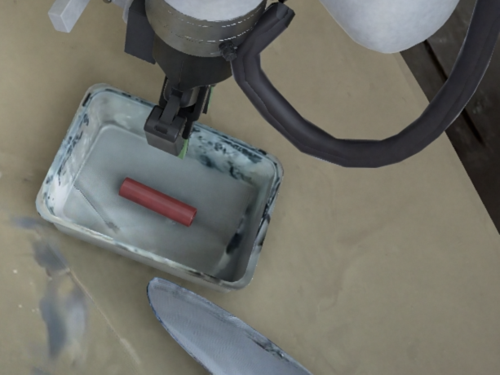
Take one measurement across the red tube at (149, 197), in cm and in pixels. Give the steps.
Real size ~ 6.7 cm
Endpoints: (121, 185), (193, 218)
Size in pixels = sqrt((193 - 121)**2 + (218 - 185)**2) = 79 px
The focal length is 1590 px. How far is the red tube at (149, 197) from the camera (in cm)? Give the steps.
Depth = focal length * real size / size in pixels = 1590 * 6.7 / 79 = 134.8 cm
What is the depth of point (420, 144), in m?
1.15
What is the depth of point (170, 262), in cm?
127.6
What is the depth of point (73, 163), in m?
1.33
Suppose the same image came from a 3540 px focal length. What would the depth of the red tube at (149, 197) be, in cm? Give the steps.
Depth = focal length * real size / size in pixels = 3540 * 6.7 / 79 = 300.2 cm
